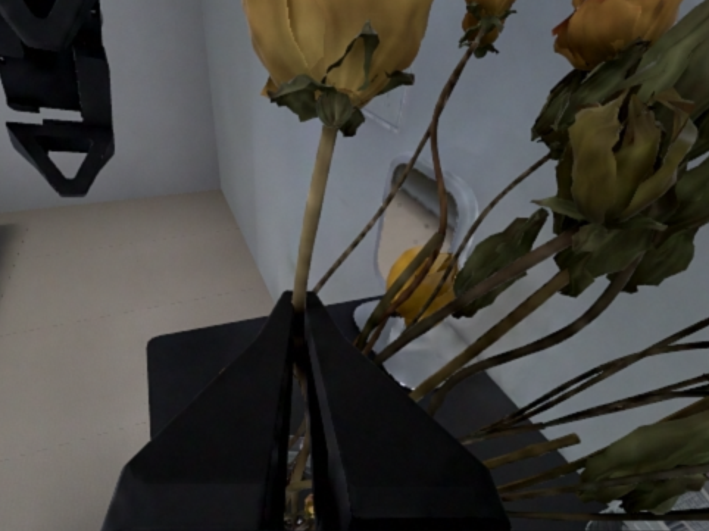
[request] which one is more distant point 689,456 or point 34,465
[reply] point 34,465
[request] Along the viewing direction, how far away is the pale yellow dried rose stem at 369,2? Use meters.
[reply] 0.066
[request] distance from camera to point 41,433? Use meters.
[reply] 0.956
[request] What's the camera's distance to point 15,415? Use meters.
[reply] 0.982
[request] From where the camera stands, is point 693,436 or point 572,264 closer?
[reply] point 693,436
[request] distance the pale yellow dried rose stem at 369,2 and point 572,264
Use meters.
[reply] 0.073
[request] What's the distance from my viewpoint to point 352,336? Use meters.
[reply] 0.543
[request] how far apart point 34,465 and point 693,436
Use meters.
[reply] 1.443
